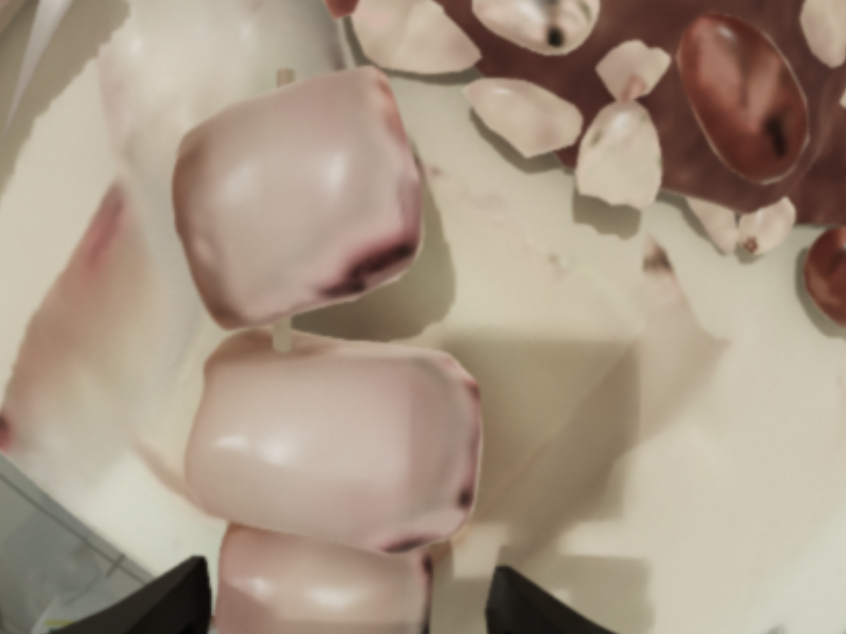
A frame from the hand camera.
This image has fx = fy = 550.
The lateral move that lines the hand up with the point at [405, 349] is 1.0 cm to the right.
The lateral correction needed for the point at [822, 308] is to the right.
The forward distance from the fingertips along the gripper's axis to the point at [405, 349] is 0.6 cm.
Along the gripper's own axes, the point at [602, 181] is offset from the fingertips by 4.6 cm to the right, 8.3 cm up and 0.6 cm forward.
